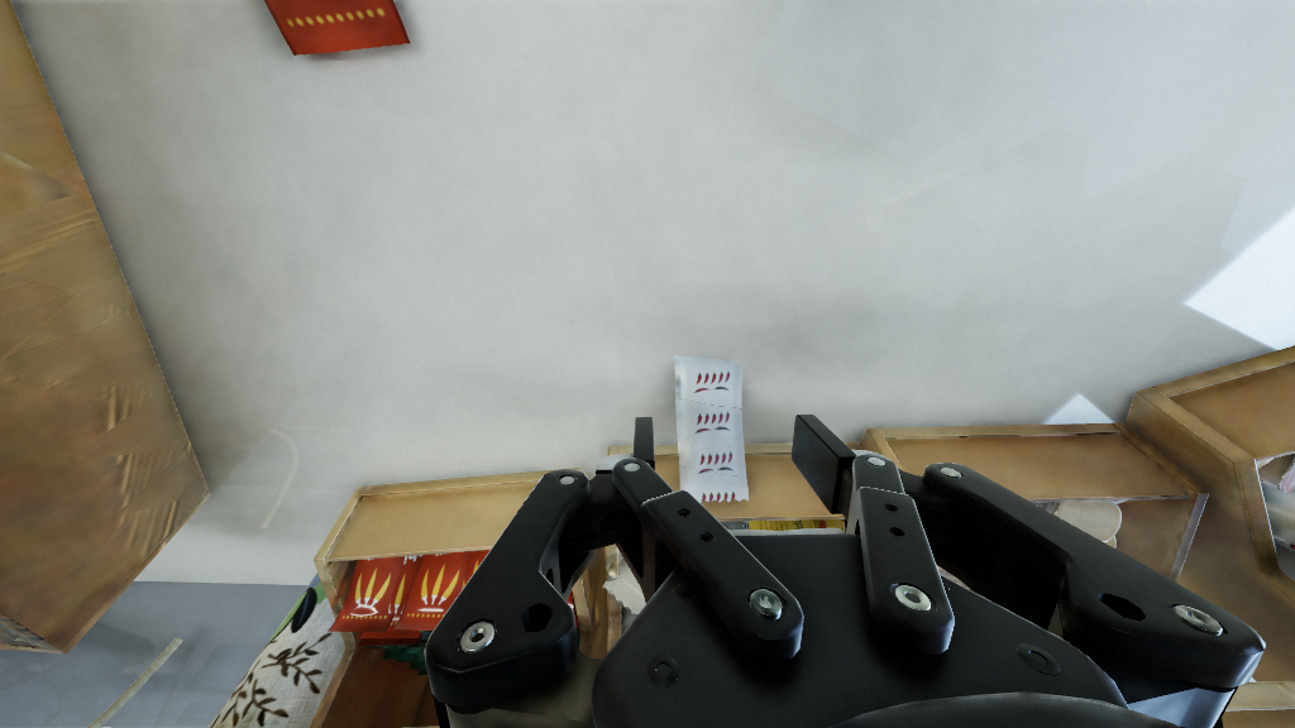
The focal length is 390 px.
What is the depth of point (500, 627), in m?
0.068
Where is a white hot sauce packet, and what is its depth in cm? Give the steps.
Location: (708, 460)
Edge pixels: (708, 359), (714, 500)
Apparent size = sqrt((714 - 708)^2 + (500 - 359)^2) = 141 px
Actual size ≈ 8.0 cm
Distance from the camera = focal length * actual size / apparent size = 390 * 8.0 / 141 = 22.1 cm
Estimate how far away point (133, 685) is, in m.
0.308
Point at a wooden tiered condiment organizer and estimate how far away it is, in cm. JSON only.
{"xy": [430, 521], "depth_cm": 25.5}
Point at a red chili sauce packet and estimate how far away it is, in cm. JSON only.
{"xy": [372, 573], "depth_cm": 25.8}
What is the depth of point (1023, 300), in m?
0.191
